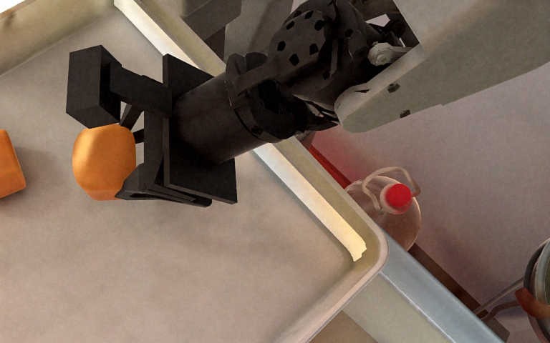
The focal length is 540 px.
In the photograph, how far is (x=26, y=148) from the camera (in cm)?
50.8

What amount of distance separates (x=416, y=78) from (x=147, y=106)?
16.6 centimetres

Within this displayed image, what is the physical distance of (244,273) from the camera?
1.599ft

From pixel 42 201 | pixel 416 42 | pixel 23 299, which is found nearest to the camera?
pixel 416 42

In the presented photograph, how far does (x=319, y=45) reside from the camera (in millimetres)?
295

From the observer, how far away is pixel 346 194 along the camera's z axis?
0.475 meters

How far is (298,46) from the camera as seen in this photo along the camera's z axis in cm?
30.3

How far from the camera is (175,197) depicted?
1.302 feet

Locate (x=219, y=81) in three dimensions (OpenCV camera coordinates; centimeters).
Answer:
(-3.7, -6.0, 35.9)

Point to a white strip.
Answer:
[323, 209]

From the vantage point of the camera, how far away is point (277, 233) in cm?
50.5

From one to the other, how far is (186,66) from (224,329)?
0.224 meters

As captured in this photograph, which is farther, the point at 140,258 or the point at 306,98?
the point at 140,258

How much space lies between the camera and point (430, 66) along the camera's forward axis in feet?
0.938

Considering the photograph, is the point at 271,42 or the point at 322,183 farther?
the point at 322,183

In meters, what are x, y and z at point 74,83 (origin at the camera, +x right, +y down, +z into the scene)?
(-0.121, -0.053, 0.326)

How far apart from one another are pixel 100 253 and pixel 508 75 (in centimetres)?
35.6

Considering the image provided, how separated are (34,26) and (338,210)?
34.5 centimetres

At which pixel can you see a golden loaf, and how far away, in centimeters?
(97, 147), 41.8 centimeters
